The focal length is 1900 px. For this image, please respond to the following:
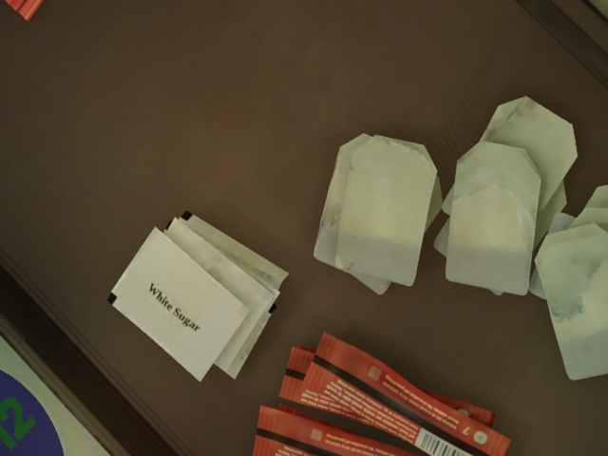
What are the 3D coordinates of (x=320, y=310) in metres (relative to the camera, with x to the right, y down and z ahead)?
(0.007, 0.037, 0.849)

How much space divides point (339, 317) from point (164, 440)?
10.9 centimetres

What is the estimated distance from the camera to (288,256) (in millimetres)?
851

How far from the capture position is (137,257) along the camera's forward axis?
0.844 meters

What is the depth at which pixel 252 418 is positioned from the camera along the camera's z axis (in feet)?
2.863

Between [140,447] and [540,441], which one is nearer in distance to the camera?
[540,441]

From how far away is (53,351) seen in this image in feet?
2.942

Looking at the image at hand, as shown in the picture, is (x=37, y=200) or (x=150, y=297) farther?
(x=37, y=200)

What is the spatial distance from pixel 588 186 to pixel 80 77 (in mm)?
245

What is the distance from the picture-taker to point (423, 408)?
0.816m

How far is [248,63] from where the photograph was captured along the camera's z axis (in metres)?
0.843

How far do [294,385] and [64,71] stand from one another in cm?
18.2

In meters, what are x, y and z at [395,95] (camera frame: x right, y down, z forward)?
(0.039, -0.057, 0.817)

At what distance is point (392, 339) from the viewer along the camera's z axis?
837 millimetres

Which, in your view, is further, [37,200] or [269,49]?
[37,200]

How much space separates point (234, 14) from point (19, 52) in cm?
11.4

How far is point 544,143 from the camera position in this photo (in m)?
0.783
